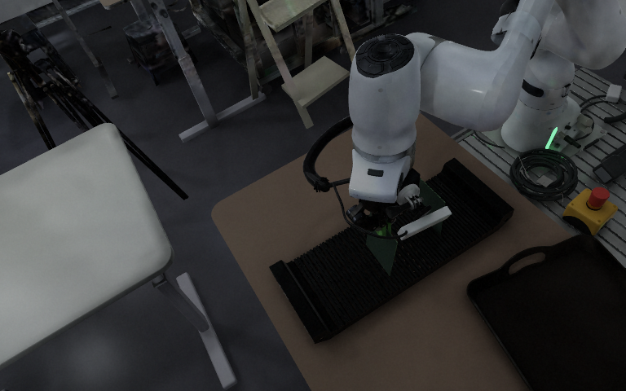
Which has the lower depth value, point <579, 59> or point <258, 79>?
Point <579, 59>
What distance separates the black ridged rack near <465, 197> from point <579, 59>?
Approx. 0.36m
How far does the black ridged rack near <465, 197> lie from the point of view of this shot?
Approx. 0.97m
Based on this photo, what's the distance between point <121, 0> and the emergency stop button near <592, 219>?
Approx. 1.85m
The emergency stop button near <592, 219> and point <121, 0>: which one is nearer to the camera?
The emergency stop button near <592, 219>
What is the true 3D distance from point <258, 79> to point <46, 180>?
Approx. 1.54m
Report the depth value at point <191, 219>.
Approx. 2.22m
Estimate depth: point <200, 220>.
Approx. 2.21m
